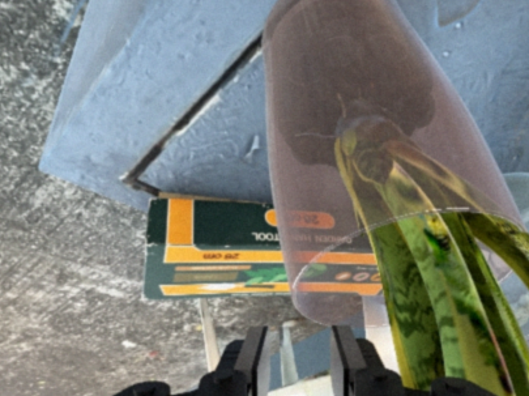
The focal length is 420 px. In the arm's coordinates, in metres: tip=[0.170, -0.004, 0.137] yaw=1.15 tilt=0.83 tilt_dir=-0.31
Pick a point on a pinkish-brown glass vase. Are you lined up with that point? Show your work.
Pinkish-brown glass vase: at (338, 160)
Going straight down, the gripper lands at: (253, 19)
Offset right in the image ~ 0.024 m
Offset up in the image ~ 0.026 m (as if seen from straight overhead; perspective puts the point's pixel below the landing spot)
Image right, in the arm's axes = (cos(yaw), sin(yaw)) = (cos(1.15), sin(1.15)) = (0.408, 0.913)
Image up, in the arm's axes = (-sin(yaw), cos(yaw)) = (-0.913, 0.408)
Move = offset right * image right + offset up * image up = 0.024 * (0.408, 0.913) + 0.026 * (-0.913, 0.408) = (-0.014, 0.033) m
Goal = tip + move = (0.170, -0.004) + (-0.014, 0.033) = (0.156, 0.029) m
Distance to move = sqrt((-0.014)**2 + 0.033**2) = 0.036 m
Lined up (within 0.02 m)? 0.036 >= 0.02, so no
